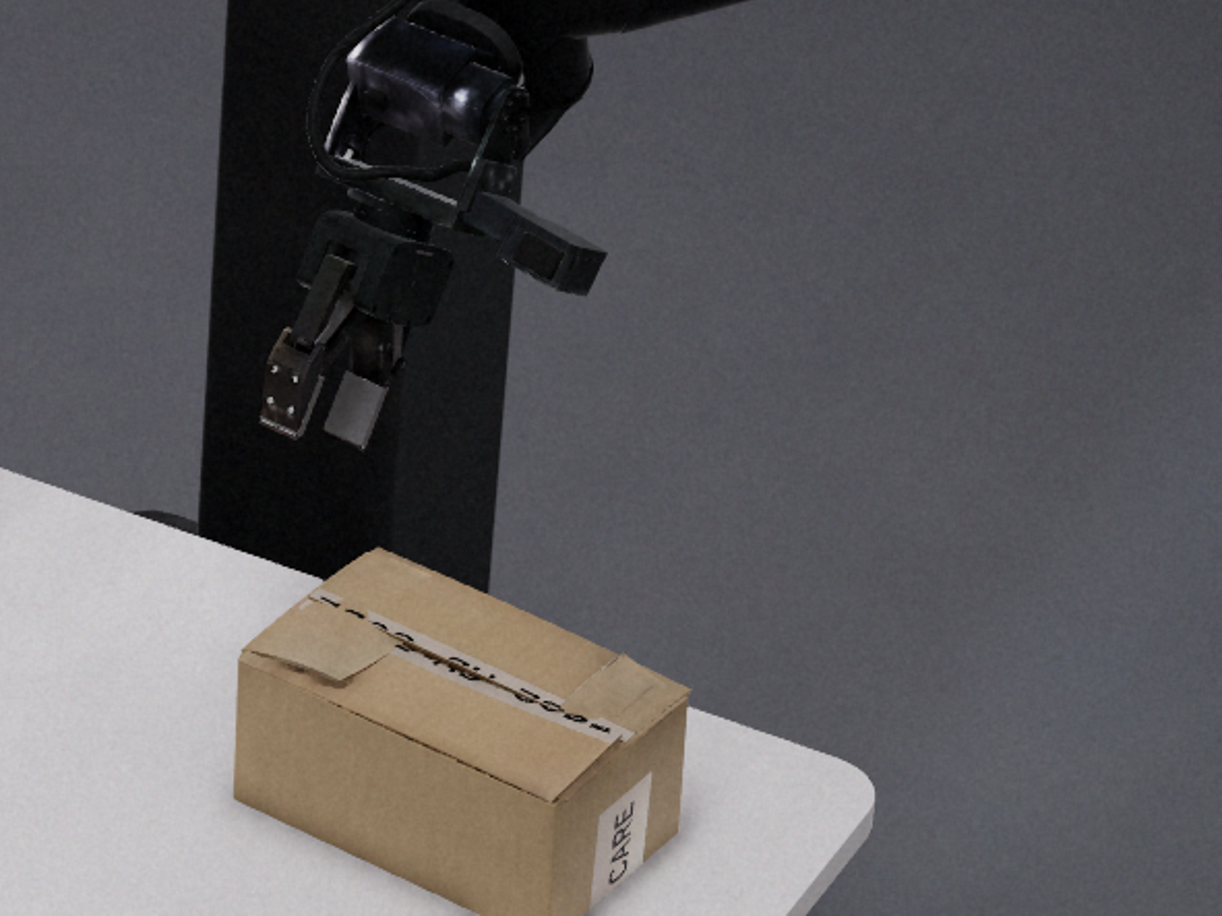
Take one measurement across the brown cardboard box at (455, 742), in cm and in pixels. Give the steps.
Actual size ≈ 27.1 cm
Opposite edges: (240, 650), (674, 835)
Size in the image = √((674 - 240)² + (835 - 650)²) = 472 px
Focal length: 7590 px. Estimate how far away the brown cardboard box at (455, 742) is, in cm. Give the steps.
Distance = focal length × actual size / size in the image = 7590 × 27.1 / 472 = 435.8 cm
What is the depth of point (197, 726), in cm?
441.4
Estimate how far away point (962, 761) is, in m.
5.788
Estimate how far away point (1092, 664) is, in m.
5.905
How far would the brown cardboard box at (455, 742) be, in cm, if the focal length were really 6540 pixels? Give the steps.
Distance = focal length × actual size / size in the image = 6540 × 27.1 / 472 = 375.5 cm
